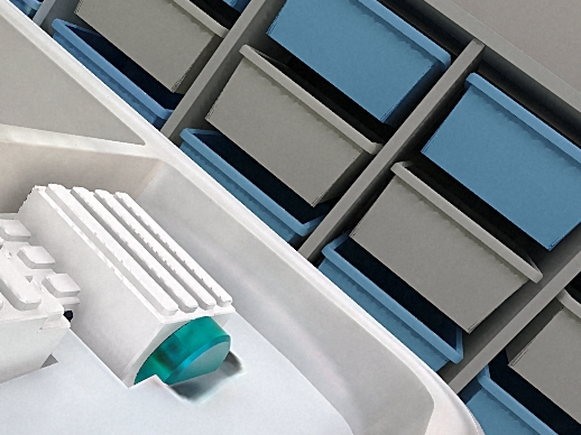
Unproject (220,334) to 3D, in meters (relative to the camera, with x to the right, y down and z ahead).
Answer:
(-0.014, 0.023, 0.139)

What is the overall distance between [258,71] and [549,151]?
0.487 m

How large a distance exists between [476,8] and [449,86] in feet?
1.650

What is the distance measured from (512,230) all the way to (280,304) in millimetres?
1490

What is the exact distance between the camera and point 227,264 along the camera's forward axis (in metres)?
0.189

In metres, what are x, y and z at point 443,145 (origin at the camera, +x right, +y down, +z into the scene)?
(0.244, -0.116, 1.255)

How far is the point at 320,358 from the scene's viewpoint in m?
0.183

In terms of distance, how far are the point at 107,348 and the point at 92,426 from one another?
0.026 meters

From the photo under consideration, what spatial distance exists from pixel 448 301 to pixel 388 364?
1.125 meters

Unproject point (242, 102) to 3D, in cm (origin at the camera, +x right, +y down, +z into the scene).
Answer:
(-8.8, -20.4, 131.4)

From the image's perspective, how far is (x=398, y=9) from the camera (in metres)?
1.548

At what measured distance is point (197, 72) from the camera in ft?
4.530

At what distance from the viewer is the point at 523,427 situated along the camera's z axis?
1258 millimetres

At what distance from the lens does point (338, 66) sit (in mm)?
1279

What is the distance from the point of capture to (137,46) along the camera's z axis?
1349mm

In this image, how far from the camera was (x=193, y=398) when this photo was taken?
0.443 feet

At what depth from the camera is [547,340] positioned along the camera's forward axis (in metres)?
1.243
